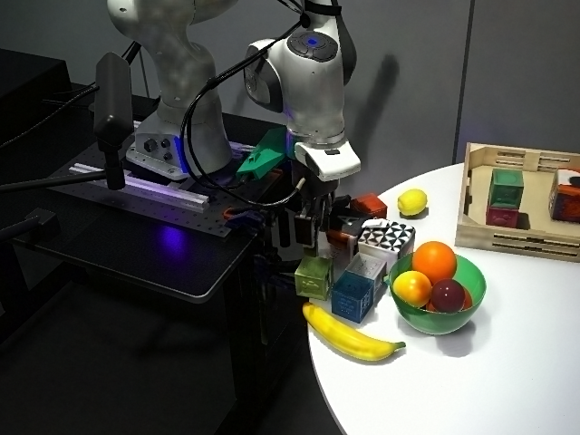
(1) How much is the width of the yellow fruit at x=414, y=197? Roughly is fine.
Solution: 6 centimeters
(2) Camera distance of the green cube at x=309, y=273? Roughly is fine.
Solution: 115 centimeters
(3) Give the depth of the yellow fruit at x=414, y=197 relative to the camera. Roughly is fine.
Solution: 131 centimeters
